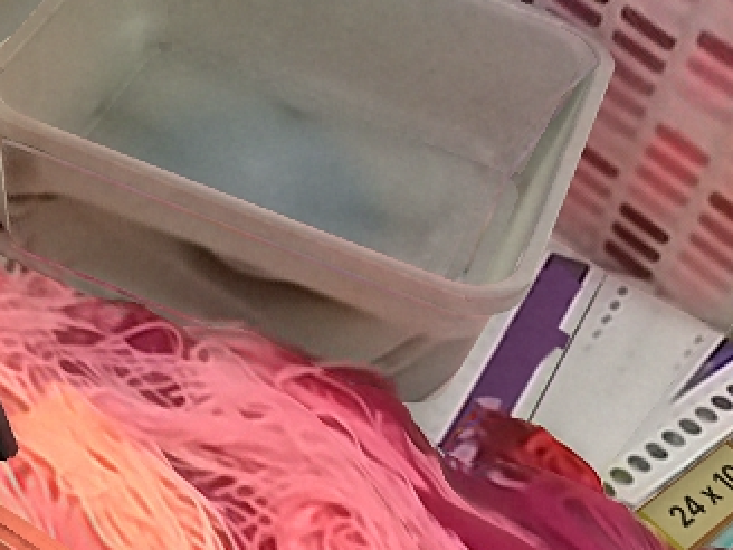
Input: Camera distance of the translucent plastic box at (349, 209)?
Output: about 760 mm
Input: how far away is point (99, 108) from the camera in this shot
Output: about 764 mm
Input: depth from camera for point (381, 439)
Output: about 632 mm
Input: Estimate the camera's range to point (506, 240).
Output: about 753 mm
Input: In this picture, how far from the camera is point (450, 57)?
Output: about 779 mm
